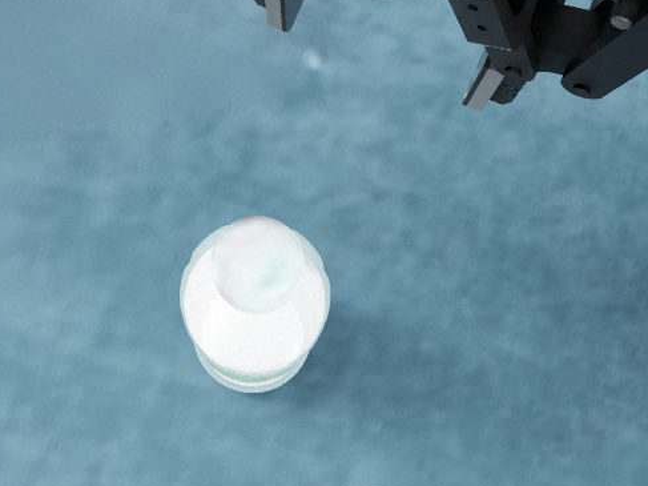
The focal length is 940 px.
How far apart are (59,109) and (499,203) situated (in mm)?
266

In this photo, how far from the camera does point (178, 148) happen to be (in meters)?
0.554

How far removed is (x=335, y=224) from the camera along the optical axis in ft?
1.809

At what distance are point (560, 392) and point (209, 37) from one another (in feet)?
0.969

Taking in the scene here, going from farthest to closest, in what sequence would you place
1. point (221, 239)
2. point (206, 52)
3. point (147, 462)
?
point (206, 52)
point (147, 462)
point (221, 239)

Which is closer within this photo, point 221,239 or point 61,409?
point 221,239

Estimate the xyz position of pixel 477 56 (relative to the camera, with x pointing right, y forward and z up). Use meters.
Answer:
(0.093, 0.572, 0.113)

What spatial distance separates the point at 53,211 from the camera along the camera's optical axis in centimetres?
54.4

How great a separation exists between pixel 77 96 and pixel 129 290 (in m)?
0.120

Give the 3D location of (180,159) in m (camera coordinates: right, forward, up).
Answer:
(-0.085, 0.553, 0.049)

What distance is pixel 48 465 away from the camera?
521mm

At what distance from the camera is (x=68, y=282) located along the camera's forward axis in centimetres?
53.8

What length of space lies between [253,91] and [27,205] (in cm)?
14.8

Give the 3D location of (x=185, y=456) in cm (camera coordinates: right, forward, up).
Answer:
(-7.8, 52.6, -12.0)

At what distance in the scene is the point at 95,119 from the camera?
0.554 metres

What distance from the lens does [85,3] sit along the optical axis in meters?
0.565

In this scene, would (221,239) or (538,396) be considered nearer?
(221,239)

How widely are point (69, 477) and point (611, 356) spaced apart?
0.319 metres

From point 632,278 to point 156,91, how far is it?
30.4 centimetres

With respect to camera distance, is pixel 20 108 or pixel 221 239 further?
pixel 20 108

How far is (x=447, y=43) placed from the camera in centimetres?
57.2

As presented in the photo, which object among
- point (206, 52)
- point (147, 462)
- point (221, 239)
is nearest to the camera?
point (221, 239)

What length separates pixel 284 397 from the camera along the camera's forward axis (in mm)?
533
